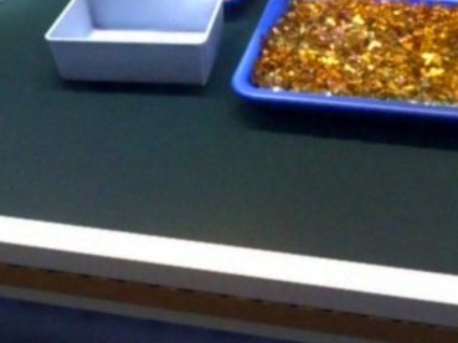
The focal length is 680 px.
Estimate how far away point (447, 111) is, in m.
0.68
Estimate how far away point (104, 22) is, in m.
0.89
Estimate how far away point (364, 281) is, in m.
0.52
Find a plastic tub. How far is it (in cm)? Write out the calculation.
Location: (117, 44)
Edge pixels: (48, 32), (222, 37)
Size in pixels = √((222 - 48)² + (37 - 32)²) = 174 px
Physical size ≈ 20.3 cm
Depth = focal length · physical size / size in pixels = 680 · 20.3 / 174 = 79.3 cm
